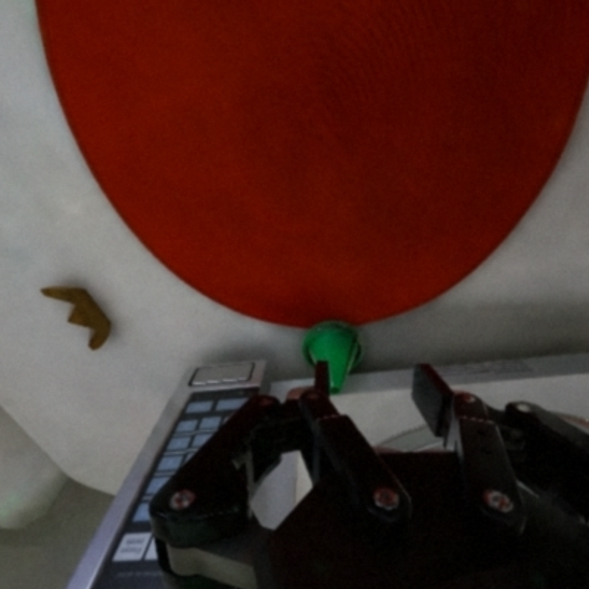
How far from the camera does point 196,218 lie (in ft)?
0.95

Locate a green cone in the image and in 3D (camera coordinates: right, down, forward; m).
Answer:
(320, 337), at (0.032, 0.053, 0.319)

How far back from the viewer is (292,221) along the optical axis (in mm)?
282

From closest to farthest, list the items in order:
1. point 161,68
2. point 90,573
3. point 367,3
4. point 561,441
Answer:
point 561,441, point 90,573, point 367,3, point 161,68

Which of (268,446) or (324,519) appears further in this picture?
(268,446)

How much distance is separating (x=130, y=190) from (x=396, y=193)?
0.730 feet

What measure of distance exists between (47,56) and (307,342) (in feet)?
0.94

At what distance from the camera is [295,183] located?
0.27 m

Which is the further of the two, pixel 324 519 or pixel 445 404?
pixel 445 404

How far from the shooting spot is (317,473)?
94 millimetres

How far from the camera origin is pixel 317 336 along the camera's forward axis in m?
0.32

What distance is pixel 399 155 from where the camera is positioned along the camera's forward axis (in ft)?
0.83

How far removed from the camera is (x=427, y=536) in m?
0.06

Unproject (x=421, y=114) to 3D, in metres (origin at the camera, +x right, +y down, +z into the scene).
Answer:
(0.097, -0.126, 0.240)

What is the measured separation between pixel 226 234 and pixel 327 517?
260mm

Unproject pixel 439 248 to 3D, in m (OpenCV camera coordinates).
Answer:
(0.138, -0.037, 0.279)

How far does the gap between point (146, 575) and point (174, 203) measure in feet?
0.88

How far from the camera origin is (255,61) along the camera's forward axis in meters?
0.24
